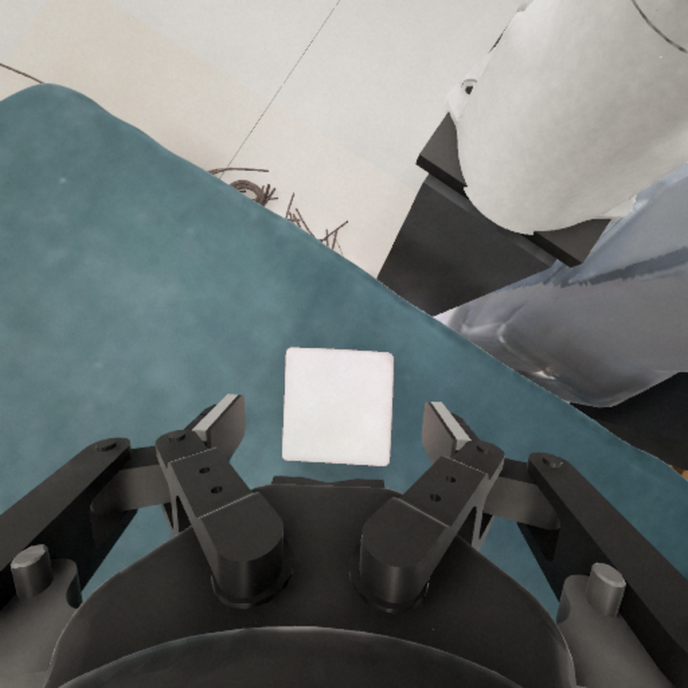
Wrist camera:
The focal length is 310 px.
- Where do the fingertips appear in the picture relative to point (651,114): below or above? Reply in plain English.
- The fingertips appear below point (651,114) in the picture.
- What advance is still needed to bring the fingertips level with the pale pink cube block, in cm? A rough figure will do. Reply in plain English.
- It's 4 centimetres.
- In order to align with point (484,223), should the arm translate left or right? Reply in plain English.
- Hmm, right.
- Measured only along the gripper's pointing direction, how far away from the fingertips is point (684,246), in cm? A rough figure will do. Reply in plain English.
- 15 centimetres.
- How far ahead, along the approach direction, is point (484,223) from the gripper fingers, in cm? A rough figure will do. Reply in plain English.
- About 16 centimetres.
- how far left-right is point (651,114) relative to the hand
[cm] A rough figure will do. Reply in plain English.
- Roughly 16 centimetres to the right for point (651,114).
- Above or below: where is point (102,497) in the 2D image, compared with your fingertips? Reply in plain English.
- Point (102,497) appears below the fingertips in the 2D image.
